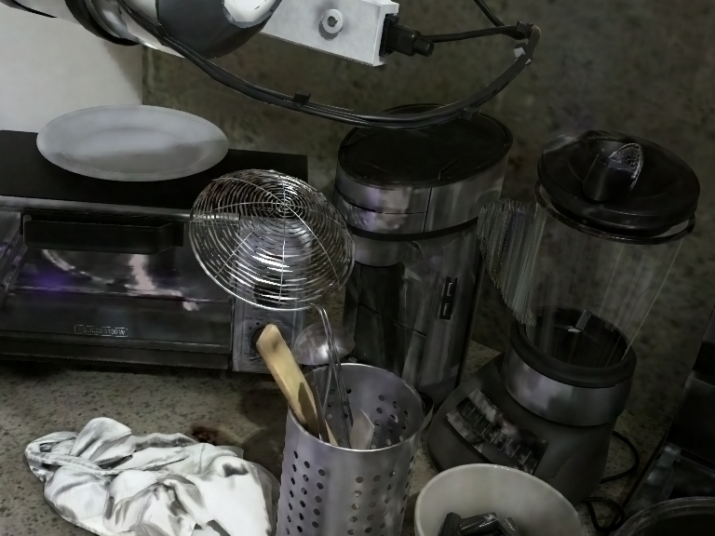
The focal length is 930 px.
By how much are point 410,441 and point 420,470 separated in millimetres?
244

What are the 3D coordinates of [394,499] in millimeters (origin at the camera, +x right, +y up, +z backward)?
(31, -198, -791)

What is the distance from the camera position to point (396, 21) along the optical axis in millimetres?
540

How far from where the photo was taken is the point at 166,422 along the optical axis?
1019mm

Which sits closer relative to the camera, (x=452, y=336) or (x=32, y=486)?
(x=32, y=486)

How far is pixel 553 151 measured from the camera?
880mm

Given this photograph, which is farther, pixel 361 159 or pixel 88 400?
pixel 88 400

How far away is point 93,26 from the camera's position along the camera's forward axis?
473 millimetres

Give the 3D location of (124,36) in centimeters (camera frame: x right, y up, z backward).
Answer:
(-12.0, 11.9, -47.8)

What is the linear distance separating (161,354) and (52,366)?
0.462ft

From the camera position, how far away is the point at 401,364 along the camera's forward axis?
1.090 m

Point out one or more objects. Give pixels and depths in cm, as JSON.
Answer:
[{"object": "round wire utensil", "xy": [319, 200], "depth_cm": 85.1}, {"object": "white plate", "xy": [144, 146], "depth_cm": 112.7}, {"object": "blender", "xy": [604, 299], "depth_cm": 86.0}]

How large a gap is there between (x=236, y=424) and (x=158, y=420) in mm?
86

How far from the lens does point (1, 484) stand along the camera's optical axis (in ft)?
2.996

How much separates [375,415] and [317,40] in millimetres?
418

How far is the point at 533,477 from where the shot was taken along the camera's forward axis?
0.888 metres

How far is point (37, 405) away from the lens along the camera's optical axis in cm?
102.0

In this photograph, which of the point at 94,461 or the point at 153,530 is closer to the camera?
the point at 153,530
